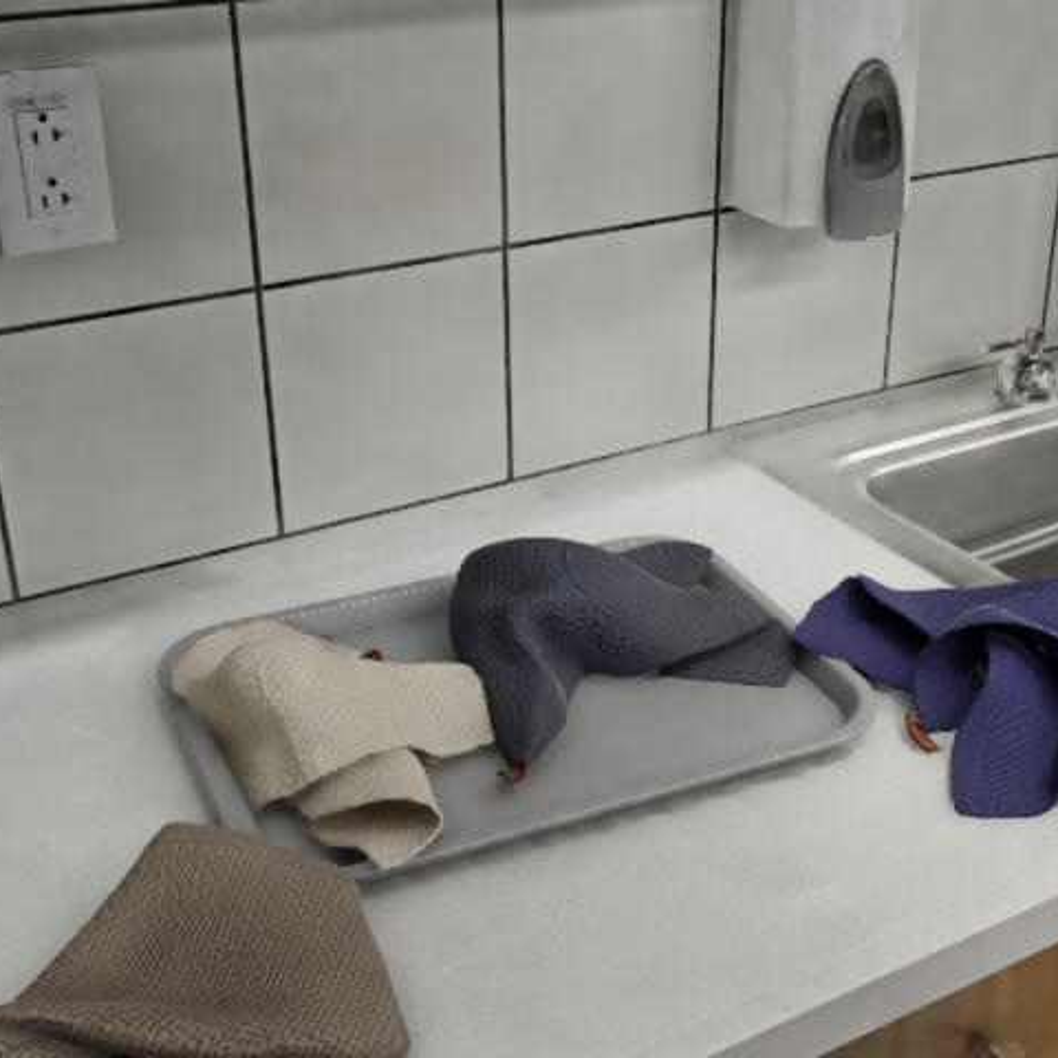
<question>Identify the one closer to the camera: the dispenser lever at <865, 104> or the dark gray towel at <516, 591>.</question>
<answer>dark gray towel</answer>
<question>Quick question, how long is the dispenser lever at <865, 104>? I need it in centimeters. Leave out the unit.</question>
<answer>14.0</answer>
